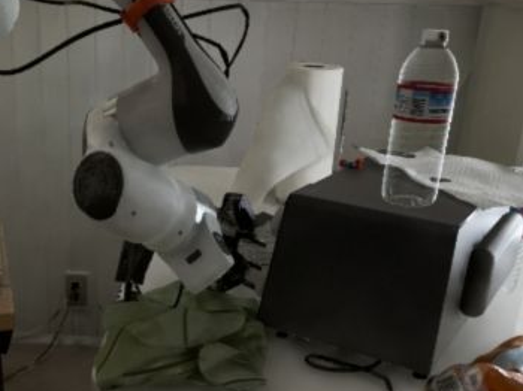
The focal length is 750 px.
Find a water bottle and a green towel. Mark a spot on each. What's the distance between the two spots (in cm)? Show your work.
Water bottle: pixel (408, 173), depth ≈ 85.1 cm
Green towel: pixel (189, 333), depth ≈ 85.4 cm
Difference in the image plane ≈ 30.9 cm
Depth difference = 85.4 - 85.1 = 0.3 cm
Total distance = √(difference in the image plane² + depth difference²) = √(30.9² + 0.3²) = 30.9 cm
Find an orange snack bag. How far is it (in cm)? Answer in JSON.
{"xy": [483, 381], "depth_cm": 85.0}
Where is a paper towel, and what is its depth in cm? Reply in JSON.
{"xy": [495, 185], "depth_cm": 97.8}
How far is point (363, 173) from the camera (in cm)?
101.7
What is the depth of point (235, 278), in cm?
99.6
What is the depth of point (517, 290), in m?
1.19
